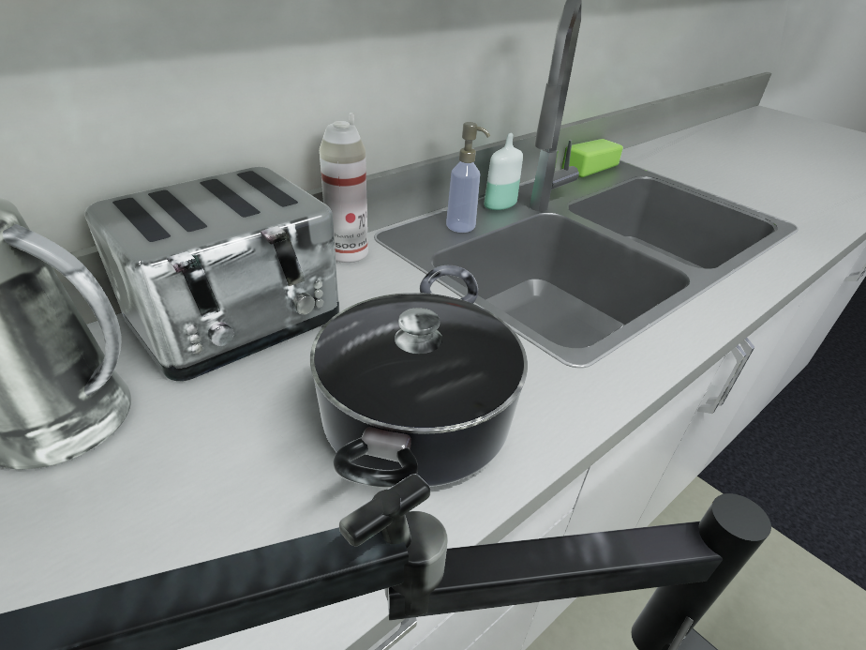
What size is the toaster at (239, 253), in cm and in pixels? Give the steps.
True span ~ 30.8 cm
Edge pixels: (117, 300), (332, 218)
Span in pixels = sqrt((332 - 117)**2 + (300 - 218)**2) = 230 px
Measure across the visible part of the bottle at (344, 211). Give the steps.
True span ~ 23.0 cm
Edge pixels: (340, 121), (347, 262)
Span in pixels = sqrt((347 - 340)**2 + (262 - 121)**2) = 141 px
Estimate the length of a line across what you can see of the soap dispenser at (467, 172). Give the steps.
True span ~ 20.0 cm
Edge pixels: (458, 232), (475, 122)
Span in pixels = sqrt((475 - 458)**2 + (232 - 122)**2) = 111 px
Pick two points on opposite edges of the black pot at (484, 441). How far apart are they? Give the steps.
True span ~ 20.3 cm
Edge pixels: (325, 432), (505, 442)
Span in pixels = sqrt((505 - 325)**2 + (442 - 432)**2) = 180 px
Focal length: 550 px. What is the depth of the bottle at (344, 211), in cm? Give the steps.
Distance from the camera = focal length * true span / span in pixels = 550 * 23.0 / 141 = 89.7 cm
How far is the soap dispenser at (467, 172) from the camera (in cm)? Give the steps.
Distance from the camera = focal length * true span / span in pixels = 550 * 20.0 / 111 = 99.1 cm
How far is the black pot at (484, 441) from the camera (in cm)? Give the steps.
Distance from the camera = focal length * true span / span in pixels = 550 * 20.3 / 180 = 62.0 cm
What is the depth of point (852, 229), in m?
1.204
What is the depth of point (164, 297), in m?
0.642
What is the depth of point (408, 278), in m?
0.953
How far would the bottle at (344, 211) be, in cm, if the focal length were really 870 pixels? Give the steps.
Distance from the camera = focal length * true span / span in pixels = 870 * 23.0 / 141 = 141.9 cm
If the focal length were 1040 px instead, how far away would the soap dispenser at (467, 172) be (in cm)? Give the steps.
Distance from the camera = focal length * true span / span in pixels = 1040 * 20.0 / 111 = 187.4 cm
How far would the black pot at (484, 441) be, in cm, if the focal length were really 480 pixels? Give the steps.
Distance from the camera = focal length * true span / span in pixels = 480 * 20.3 / 180 = 54.1 cm
